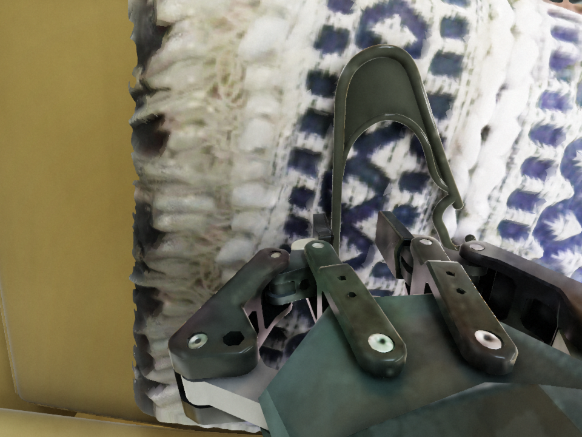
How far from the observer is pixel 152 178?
0.201 meters

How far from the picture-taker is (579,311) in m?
0.081

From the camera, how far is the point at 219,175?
182 millimetres

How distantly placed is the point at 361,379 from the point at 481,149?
0.546 ft

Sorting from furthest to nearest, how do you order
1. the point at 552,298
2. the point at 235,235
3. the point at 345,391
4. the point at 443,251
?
the point at 235,235 → the point at 443,251 → the point at 552,298 → the point at 345,391

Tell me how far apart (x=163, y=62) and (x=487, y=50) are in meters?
0.190

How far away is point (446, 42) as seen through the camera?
0.162m

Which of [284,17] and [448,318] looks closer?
[448,318]

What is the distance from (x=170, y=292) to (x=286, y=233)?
4.12 inches

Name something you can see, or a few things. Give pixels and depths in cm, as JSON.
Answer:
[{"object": "dark clothes hanger", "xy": [383, 75], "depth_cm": 15.2}]

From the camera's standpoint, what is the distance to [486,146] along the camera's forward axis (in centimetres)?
17.4

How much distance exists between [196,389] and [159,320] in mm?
181

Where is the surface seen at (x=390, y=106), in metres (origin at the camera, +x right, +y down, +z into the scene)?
(0.054, -0.061, 0.157)

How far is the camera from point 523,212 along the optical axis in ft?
0.611

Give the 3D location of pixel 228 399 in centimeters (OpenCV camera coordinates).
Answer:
(-1.6, 4.6, 7.4)

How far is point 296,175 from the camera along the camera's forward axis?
17.6 centimetres

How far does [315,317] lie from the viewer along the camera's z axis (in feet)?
0.377
